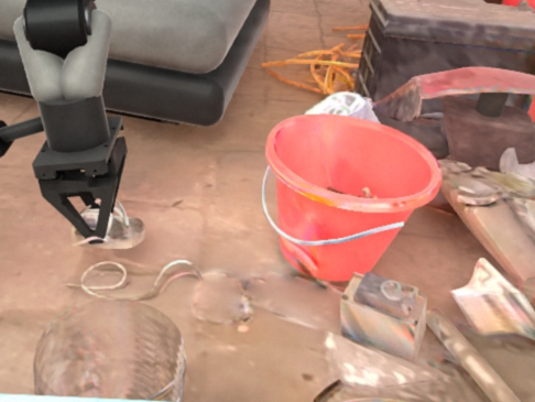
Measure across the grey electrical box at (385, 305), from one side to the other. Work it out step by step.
Real size: about 6.8 cm
Edges: (372, 345), (394, 279)
Size in pixels = sqrt((394 - 372)^2 + (345 - 279)^2) = 70 px
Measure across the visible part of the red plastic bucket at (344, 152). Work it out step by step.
Real size: about 18.3 cm
Edges: (280, 247), (386, 125)
Size in pixels = sqrt((386 - 280)^2 + (247 - 125)^2) = 162 px
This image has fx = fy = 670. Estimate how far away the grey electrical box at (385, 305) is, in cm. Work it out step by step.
Depth = focal length * real size / size in pixels = 670 * 6.8 / 70 = 65.1 cm
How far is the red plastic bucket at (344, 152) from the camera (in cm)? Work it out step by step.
Depth = focal length * real size / size in pixels = 670 * 18.3 / 162 = 75.7 cm
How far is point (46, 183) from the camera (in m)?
0.595
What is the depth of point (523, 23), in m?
0.913
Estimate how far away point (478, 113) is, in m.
0.814
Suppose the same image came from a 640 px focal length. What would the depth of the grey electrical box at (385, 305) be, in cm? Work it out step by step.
Depth = focal length * real size / size in pixels = 640 * 6.8 / 70 = 62.2 cm
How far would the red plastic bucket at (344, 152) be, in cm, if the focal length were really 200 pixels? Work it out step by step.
Depth = focal length * real size / size in pixels = 200 * 18.3 / 162 = 22.6 cm
